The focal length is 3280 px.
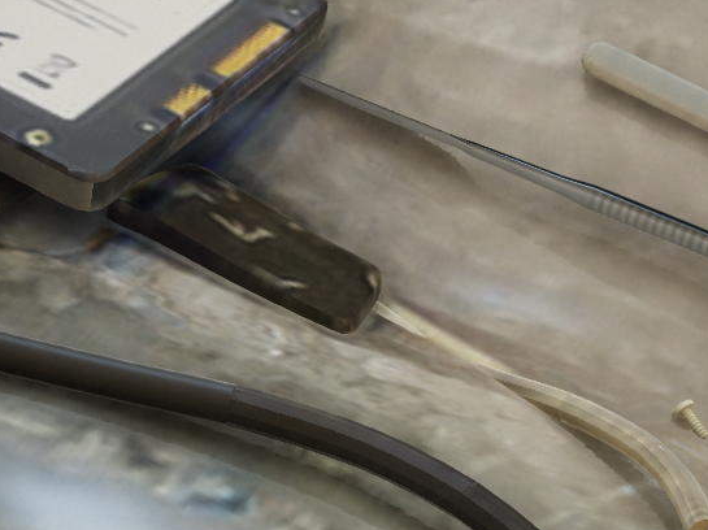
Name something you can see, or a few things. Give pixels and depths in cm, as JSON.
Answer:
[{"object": "black cable", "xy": [42, 355], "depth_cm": 46.3}, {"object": "dark cable connector", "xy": [214, 207], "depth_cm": 51.0}]

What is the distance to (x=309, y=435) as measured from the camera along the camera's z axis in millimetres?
454

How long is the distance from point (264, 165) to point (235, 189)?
11 millimetres

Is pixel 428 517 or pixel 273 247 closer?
pixel 428 517

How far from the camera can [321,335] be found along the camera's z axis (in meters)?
0.495

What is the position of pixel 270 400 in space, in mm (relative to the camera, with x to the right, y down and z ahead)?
(-12, 19, 456)

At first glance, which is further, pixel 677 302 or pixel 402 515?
pixel 677 302

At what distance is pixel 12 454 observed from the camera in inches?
17.87

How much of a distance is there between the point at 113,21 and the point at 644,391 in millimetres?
104

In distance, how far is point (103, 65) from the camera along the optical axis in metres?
0.515

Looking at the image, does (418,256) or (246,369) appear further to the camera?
(418,256)

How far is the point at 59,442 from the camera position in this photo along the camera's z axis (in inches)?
17.98

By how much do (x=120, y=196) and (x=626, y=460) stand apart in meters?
0.088

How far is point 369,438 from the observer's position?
45.2 cm

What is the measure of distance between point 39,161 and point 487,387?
0.247 feet

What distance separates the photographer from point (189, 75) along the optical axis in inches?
20.32

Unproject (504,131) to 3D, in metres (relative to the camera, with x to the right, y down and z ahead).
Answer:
(0.024, -0.022, 0.531)

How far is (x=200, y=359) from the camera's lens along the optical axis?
47.8cm
